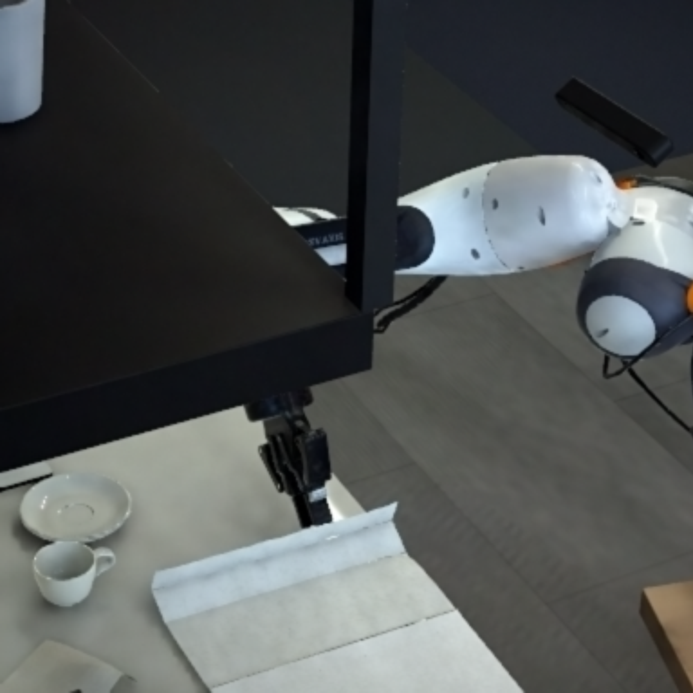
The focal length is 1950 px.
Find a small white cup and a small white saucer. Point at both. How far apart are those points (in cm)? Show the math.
Small white cup: pixel (53, 562), depth: about 205.5 cm
Small white saucer: pixel (109, 508), depth: about 216.5 cm
Gap across the image: about 6.2 cm
Depth gap = 216.5 - 205.5 = 11.0 cm
Total distance = sqrt(gap across the image^2 + depth gap^2) = sqrt(6.2^2 + 11.0^2) = 12.6 cm
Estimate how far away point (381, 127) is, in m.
1.25
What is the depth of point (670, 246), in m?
1.83
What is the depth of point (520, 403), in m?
3.89
